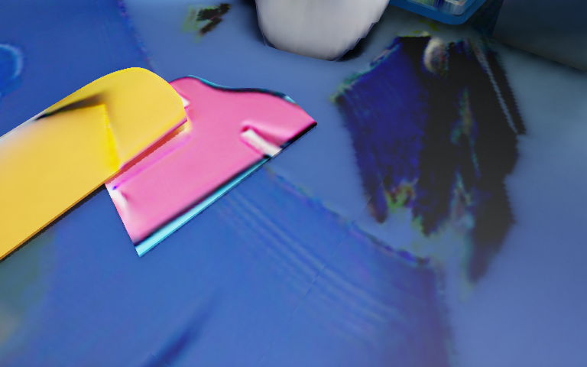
Measured from the camera, the yellow card at pixel (x=41, y=184) is 14.3 centimetres away.
Depth-wise, of the spot at (x=407, y=56) and the spot at (x=127, y=154), the nearer is the spot at (x=127, y=154).
Of the spot at (x=306, y=246) and the spot at (x=538, y=55), the camera is closer to the spot at (x=306, y=246).
From the lens, the spot at (x=267, y=121) is about 16.5 centimetres away.
The spot at (x=572, y=190) lies at roughly 14.8 centimetres from the camera.
